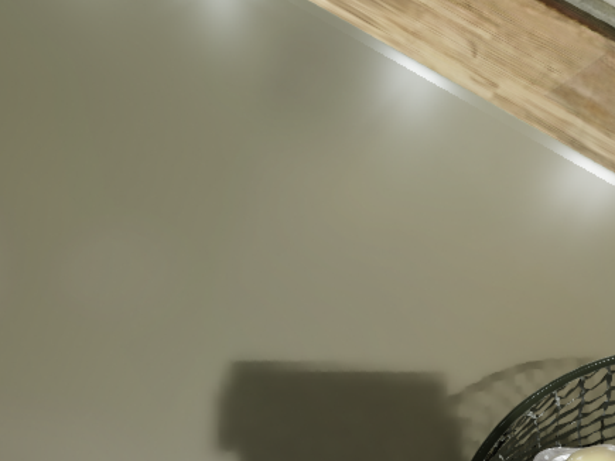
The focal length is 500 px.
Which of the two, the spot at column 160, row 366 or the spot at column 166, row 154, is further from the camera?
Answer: The spot at column 166, row 154
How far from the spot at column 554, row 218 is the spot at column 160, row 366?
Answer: About 25.0 cm
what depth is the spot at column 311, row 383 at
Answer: About 24.7 cm
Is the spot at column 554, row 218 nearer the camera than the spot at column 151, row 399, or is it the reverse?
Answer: The spot at column 151, row 399
